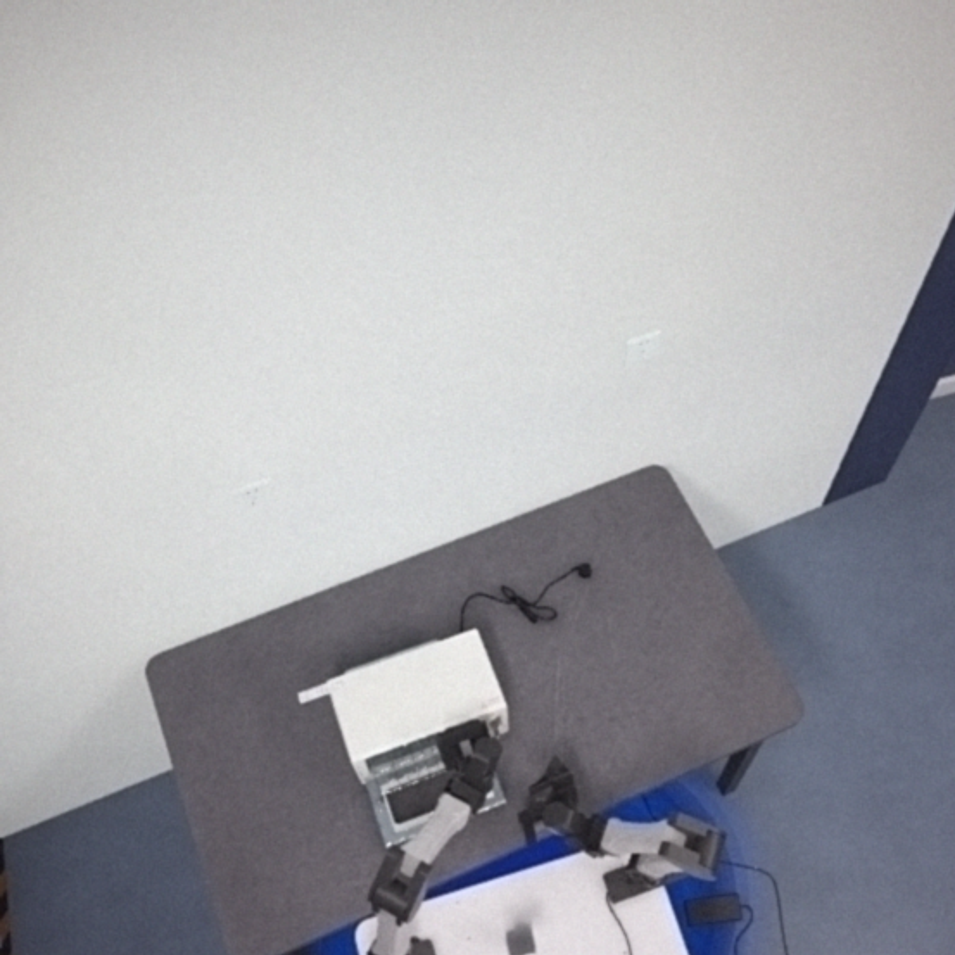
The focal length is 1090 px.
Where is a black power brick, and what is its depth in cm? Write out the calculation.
Location: (712, 905)
Endpoints: (685, 913), (740, 906)
Span in pixels = √((740 - 685)² + (913 - 906)²) = 55 px
Real span ≈ 15.9 cm
Depth = focal length × real span / span in pixels = 1090 × 15.9 / 55 = 315.1 cm
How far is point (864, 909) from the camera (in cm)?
317.0
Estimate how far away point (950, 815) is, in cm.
329.9
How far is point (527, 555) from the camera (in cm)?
283.8
